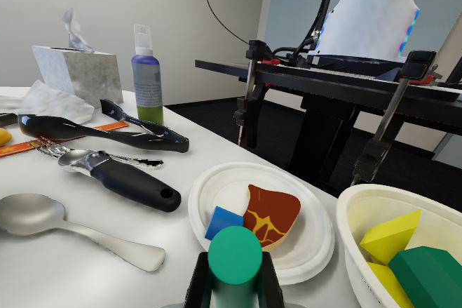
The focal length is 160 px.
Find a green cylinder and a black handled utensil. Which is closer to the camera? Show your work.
Green cylinder: at (241, 248), depth ~ 8.6 cm
Black handled utensil: at (80, 161), depth ~ 19.8 cm
Compare the depths: 8.6 < 19.8
Answer: green cylinder
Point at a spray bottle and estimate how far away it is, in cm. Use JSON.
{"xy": [147, 108], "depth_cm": 33.9}
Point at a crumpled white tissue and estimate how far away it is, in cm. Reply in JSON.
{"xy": [62, 104], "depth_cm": 33.7}
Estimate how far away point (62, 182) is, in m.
0.203
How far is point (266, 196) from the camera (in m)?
0.202
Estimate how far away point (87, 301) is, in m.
0.115
